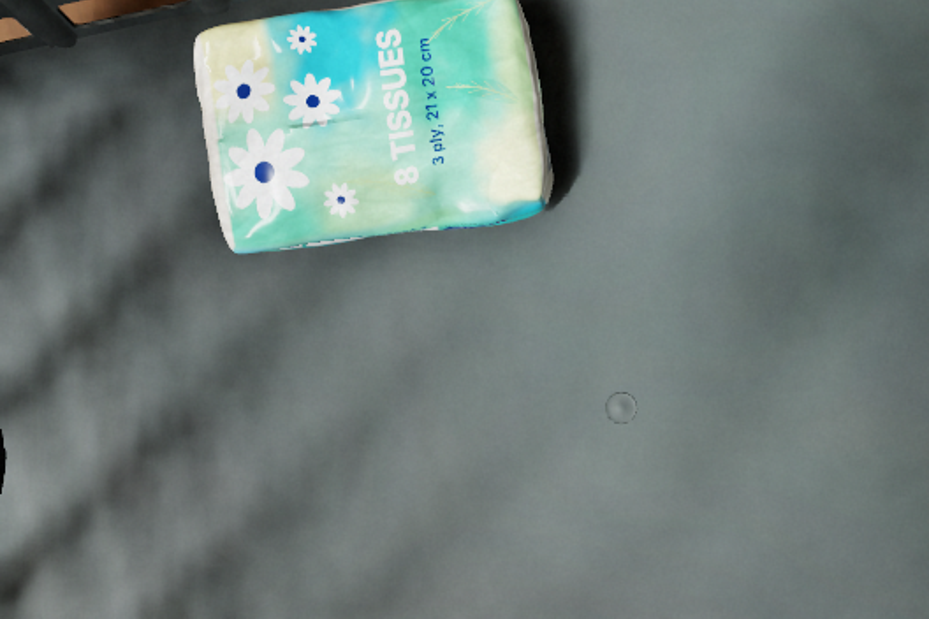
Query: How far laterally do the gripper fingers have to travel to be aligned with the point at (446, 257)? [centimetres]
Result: left by 3.1
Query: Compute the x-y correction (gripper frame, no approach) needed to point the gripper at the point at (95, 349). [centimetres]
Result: left by 11.5 / down by 9.7
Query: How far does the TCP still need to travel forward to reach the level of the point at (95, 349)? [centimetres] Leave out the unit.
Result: 16.5
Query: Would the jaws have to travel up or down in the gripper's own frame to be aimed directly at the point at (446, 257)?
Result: down
